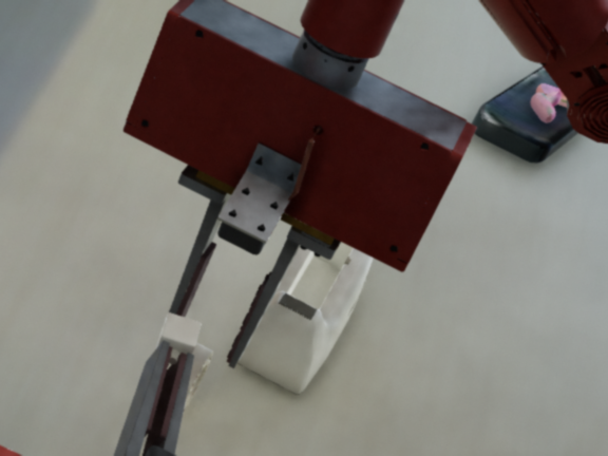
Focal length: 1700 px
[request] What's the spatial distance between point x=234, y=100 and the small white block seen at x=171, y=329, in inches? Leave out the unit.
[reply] 4.7
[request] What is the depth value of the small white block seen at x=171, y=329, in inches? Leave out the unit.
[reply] 32.5
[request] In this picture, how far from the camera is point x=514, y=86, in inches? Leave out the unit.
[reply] 49.3
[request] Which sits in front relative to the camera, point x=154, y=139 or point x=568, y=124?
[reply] point x=154, y=139
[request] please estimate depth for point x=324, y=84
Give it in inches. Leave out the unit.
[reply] 33.1
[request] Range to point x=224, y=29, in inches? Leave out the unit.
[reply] 33.5
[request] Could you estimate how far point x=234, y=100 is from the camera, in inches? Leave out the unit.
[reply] 33.6
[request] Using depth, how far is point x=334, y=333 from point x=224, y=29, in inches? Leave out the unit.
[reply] 9.2
